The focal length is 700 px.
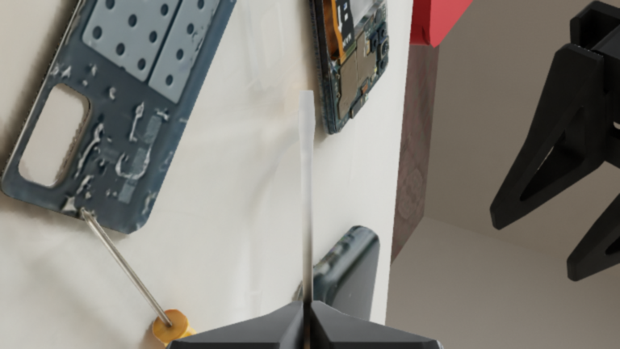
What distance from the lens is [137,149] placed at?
0.815ft

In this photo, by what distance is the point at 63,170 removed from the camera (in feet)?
0.720

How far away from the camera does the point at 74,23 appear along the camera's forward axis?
0.206 m

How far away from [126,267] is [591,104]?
20.1 cm

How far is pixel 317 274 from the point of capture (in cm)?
41.8

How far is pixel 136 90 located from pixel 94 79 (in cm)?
2.1

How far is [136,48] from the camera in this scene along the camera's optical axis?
23.3 cm

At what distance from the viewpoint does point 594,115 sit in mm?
307

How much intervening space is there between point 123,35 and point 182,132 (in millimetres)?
50

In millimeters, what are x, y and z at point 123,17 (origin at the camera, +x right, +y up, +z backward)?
(-59, 50, -224)

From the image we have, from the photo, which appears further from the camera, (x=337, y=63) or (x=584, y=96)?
(x=337, y=63)

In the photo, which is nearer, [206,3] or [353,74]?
[206,3]

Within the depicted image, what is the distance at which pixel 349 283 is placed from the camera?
433 millimetres

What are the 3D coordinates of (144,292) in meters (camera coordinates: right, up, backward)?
(-0.061, -0.044, -0.261)

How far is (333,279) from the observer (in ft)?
1.372

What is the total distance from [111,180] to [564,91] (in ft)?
0.601

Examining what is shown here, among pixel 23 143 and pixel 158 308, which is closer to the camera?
pixel 23 143
